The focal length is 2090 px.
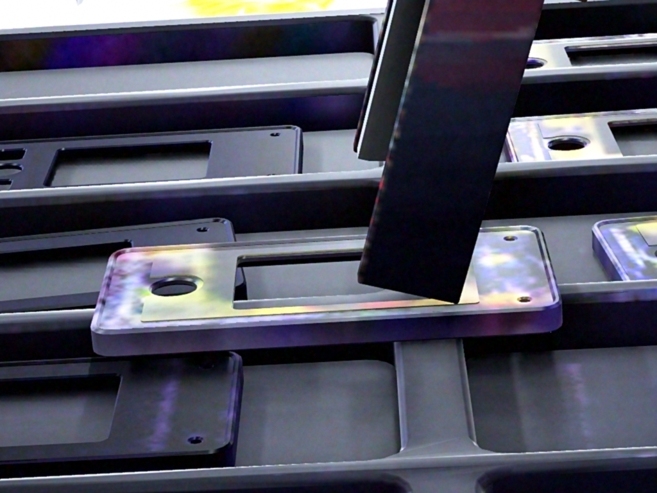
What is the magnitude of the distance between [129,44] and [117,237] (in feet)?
0.618

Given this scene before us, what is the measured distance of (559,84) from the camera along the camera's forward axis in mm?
638

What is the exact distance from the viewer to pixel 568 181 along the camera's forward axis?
21.94 inches

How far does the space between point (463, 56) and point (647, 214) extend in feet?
0.532

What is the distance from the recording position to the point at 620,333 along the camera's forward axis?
1.566 ft

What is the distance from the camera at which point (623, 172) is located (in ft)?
1.826

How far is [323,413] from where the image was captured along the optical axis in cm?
45.5

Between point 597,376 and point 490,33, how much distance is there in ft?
0.311

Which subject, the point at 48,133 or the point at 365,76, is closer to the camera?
the point at 48,133

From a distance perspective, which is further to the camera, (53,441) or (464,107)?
(53,441)

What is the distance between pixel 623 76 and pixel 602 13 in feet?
0.286

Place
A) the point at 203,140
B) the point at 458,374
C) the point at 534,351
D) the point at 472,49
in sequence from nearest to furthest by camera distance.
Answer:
the point at 472,49 < the point at 458,374 < the point at 534,351 < the point at 203,140

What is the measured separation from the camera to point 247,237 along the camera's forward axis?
1.839ft

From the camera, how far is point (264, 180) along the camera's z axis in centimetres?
56.3

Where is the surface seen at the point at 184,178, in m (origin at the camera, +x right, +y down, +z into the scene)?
(-0.042, -0.020, 0.609)

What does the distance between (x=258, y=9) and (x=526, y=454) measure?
0.693 meters

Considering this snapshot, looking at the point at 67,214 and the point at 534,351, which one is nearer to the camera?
the point at 534,351

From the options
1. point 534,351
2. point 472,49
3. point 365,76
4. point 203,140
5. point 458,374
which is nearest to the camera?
point 472,49

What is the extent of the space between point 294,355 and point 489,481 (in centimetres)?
9.5

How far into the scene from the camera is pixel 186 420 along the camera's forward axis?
442 mm

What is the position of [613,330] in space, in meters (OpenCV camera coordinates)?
(0.065, 0.019, 0.477)

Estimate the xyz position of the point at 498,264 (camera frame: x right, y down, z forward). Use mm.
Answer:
(39, 4, 480)

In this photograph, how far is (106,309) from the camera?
46.9 cm
